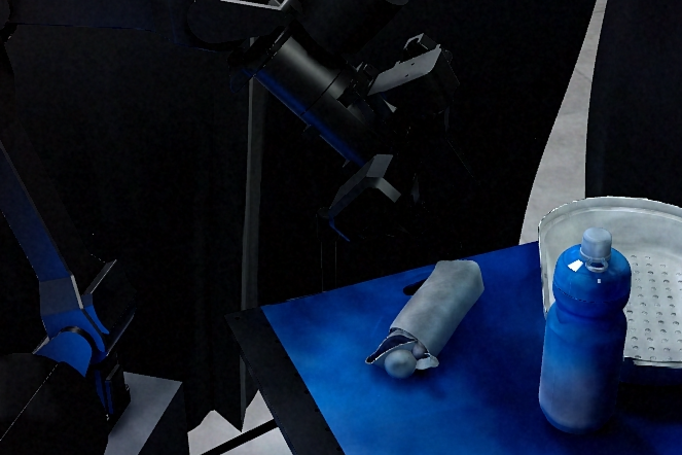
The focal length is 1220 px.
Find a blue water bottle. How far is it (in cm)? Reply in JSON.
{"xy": [584, 403], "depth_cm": 113.8}
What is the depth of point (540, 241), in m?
1.381
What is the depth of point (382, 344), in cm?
123.4
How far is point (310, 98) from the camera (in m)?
0.913
